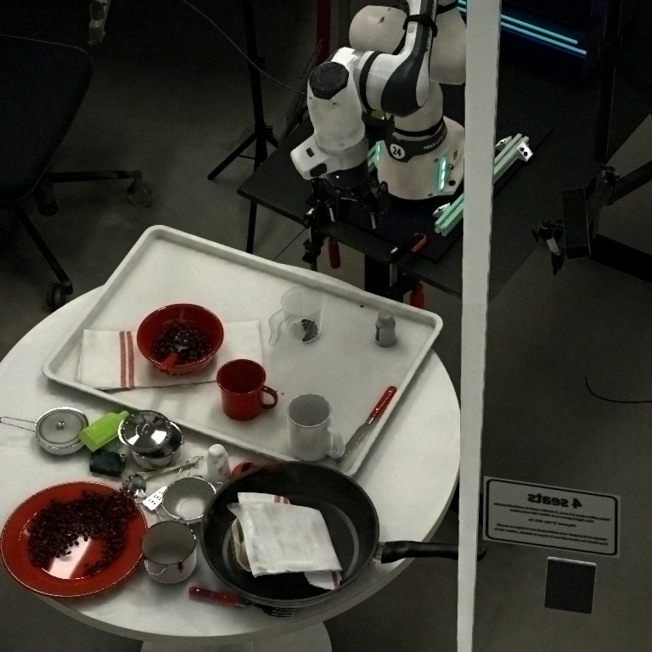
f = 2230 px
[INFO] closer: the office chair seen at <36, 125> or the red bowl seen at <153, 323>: red bowl
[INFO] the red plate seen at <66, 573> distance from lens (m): 3.88
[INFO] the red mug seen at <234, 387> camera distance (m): 4.15
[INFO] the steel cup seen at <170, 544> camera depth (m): 3.91
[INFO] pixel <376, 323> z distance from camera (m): 4.20
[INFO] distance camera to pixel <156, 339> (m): 4.23
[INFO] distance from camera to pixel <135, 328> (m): 4.28
